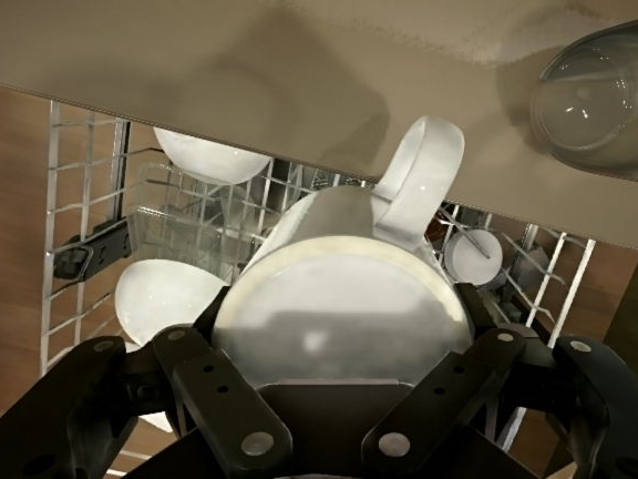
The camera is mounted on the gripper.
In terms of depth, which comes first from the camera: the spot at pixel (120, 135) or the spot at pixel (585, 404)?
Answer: the spot at pixel (585, 404)
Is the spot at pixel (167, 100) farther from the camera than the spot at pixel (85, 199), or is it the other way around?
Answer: the spot at pixel (85, 199)
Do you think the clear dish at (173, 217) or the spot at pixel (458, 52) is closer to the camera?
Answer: the spot at pixel (458, 52)
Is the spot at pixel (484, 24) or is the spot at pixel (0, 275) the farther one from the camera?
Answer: the spot at pixel (0, 275)
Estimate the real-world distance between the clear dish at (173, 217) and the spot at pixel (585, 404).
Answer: 451 mm
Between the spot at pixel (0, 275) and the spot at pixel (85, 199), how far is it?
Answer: 1071 mm
